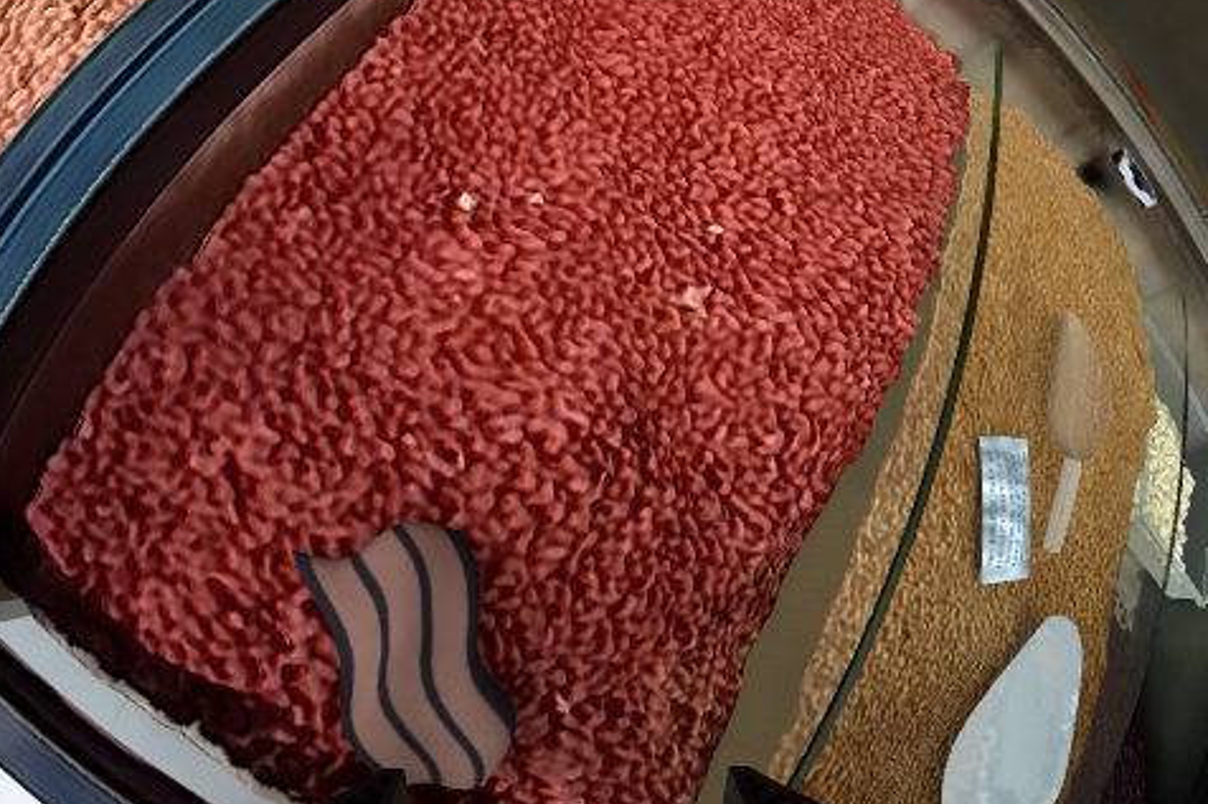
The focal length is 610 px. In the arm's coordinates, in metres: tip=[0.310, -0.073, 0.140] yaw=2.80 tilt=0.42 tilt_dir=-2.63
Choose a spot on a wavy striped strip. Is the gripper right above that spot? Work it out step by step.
Wavy striped strip: pixel (465, 731)
Where the gripper would land: (479, 683)
Gap right in the image ≈ -0.006 m
Gap up in the image ≈ -0.024 m
Image right, in the arm's axes = (cos(yaw), sin(yaw)) = (cos(2.80), sin(2.80)) = (-0.942, 0.335)
Image up, in the arm's axes = (-sin(yaw), cos(yaw)) = (-0.335, -0.942)
Move = gap right × image right + gap up × image up = -0.006 × (-0.942, 0.335) + (-0.024) × (-0.335, -0.942) = (0.014, 0.021) m
New position = tip + move = (0.310, -0.073) + (0.014, 0.021) = (0.324, -0.052) m
Distance to move = √(0.014² + 0.021²) = 0.025 m
Lined up (within 0.02 m)? 0.025 ≥ 0.02, so no
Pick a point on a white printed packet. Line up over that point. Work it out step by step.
White printed packet: pixel (1003, 554)
Where the gripper would land: (479, 683)
Gap right in the image ≈ 0.335 m
Gap up in the image ≈ 0.034 m
Image right, in the arm's axes = (cos(yaw), sin(yaw)) = (cos(2.80), sin(2.80)) = (-0.942, 0.335)
Image up, in the arm's axes = (-sin(yaw), cos(yaw)) = (-0.335, -0.942)
Move = gap right × image right + gap up × image up = 0.335 × (-0.942, 0.335) + 0.034 × (-0.335, -0.942) = (-0.327, 0.080) m
New position = tip + move = (0.310, -0.073) + (-0.327, 0.080) = (-0.017, 0.007) m
Distance to move = √((-0.327)² + 0.080²) = 0.337 m
Lined up already (within 0.02 m)? 0.337 ≥ 0.02, so no
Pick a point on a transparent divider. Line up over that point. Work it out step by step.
Transparent divider: pixel (866, 500)
Where the gripper would land: (479, 683)
Gap right in the image ≈ 0.217 m
Gap up in the image ≈ 0.078 m
Image right, in the arm's axes = (cos(yaw), sin(yaw)) = (cos(2.80), sin(2.80)) = (-0.942, 0.335)
Image up, in the arm's axes = (-sin(yaw), cos(yaw)) = (-0.335, -0.942)
Move = gap right × image right + gap up × image up = 0.217 × (-0.942, 0.335) + 0.078 × (-0.335, -0.942) = (-0.231, -0.001) m
New position = tip + move = (0.310, -0.073) + (-0.231, -0.001) = (0.079, -0.074) m
Distance to move = √((-0.231)² + (-0.001)²) = 0.231 m
Lined up already (within 0.02 m)? 0.231 ≥ 0.02, so no
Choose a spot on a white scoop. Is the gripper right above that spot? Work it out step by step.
White scoop: pixel (1013, 759)
Where the gripper would land: (479, 683)
Gap right in the image ≈ 0.335 m
Gap up in the image ≈ -0.109 m
Image right, in the arm's axes = (cos(yaw), sin(yaw)) = (cos(2.80), sin(2.80)) = (-0.942, 0.335)
Image up, in the arm's axes = (-sin(yaw), cos(yaw)) = (-0.335, -0.942)
Move = gap right × image right + gap up × image up = 0.335 × (-0.942, 0.335) + (-0.109) × (-0.335, -0.942) = (-0.279, 0.215) m
New position = tip + move = (0.310, -0.073) + (-0.279, 0.215) = (0.031, 0.142) m
Distance to move = √((-0.279)² + 0.215²) = 0.352 m
Lined up (within 0.02 m)? 0.352 ≥ 0.02, so no
